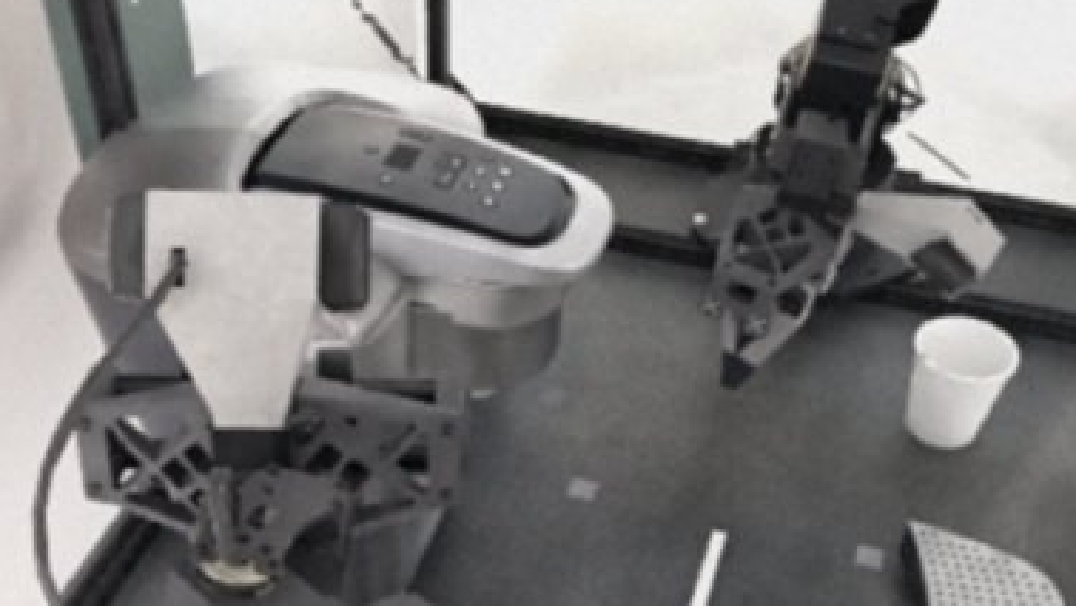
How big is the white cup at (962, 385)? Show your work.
Real size: about 10.0 cm
Endpoints: (956, 446), (969, 318)
Apparent size = sqrt((969 - 956)^2 + (446 - 318)^2) = 129 px
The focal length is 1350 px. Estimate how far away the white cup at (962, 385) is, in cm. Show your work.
Depth = focal length * real size / apparent size = 1350 * 10.0 / 129 = 104.7 cm
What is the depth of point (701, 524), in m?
1.015
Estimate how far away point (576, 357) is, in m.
1.153
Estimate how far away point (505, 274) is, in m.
0.751
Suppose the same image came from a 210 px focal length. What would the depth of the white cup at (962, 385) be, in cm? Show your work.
Depth = focal length * real size / apparent size = 210 * 10.0 / 129 = 16.3 cm
